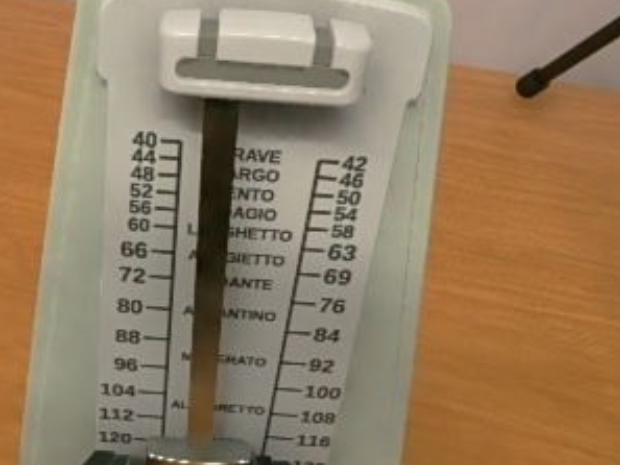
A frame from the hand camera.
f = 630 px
| the spot at (224, 213) z-depth | 7cm |
| the spot at (328, 399) z distance from camera | 9cm |
| the spot at (3, 49) depth | 49cm |
| 3D dist the spot at (529, 393) to the spot at (268, 117) | 26cm |
| camera-to-spot at (268, 117) distance | 7cm |
| depth at the spot at (76, 297) | 8cm |
| the spot at (51, 257) depth from viewpoint | 8cm |
| camera-to-spot at (529, 393) distance | 30cm |
